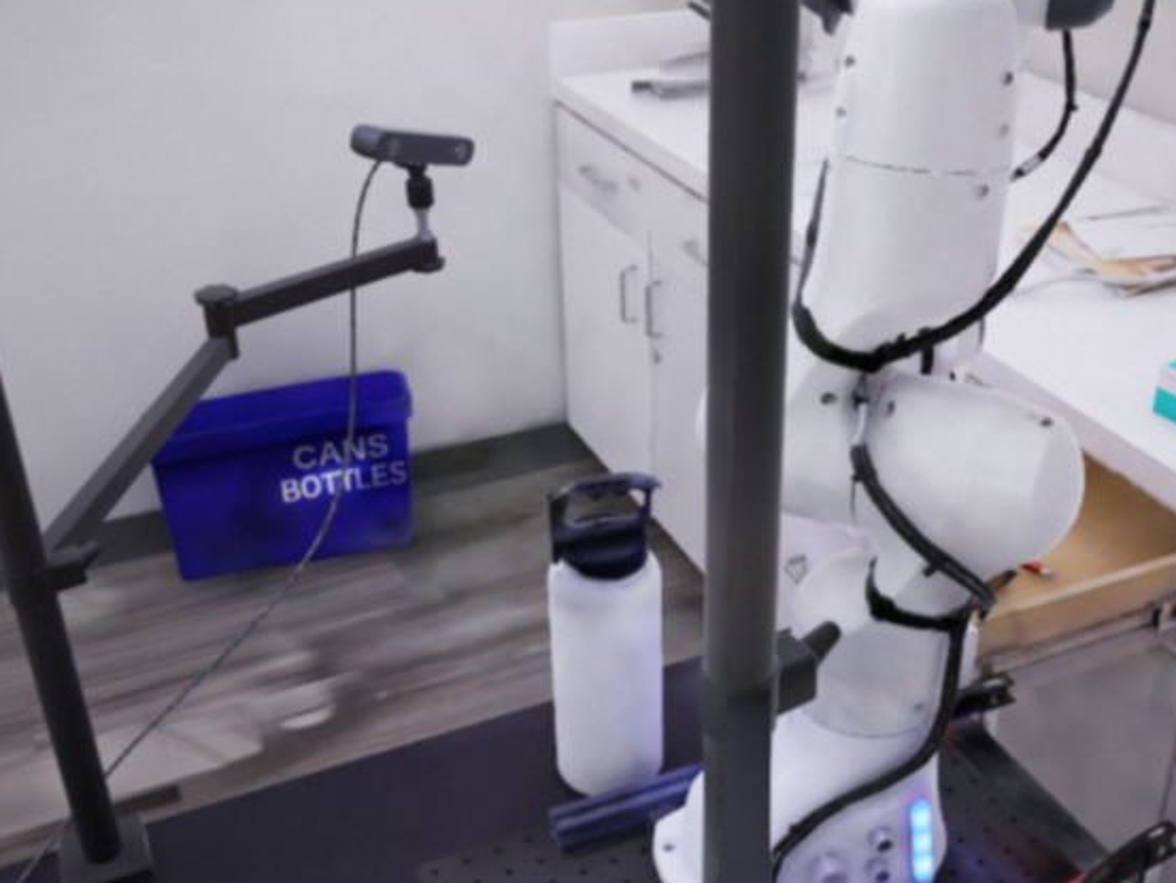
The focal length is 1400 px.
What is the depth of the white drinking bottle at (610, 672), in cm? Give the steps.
Real span ≈ 8.7 cm
Endpoints: (552, 672), (661, 672)
Span in pixels = 661 − 552 = 109 px
Depth = focal length × real span / span in pixels = 1400 × 8.7 / 109 = 111.7 cm
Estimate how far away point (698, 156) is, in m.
2.308
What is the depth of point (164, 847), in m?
1.113
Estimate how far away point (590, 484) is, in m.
1.055
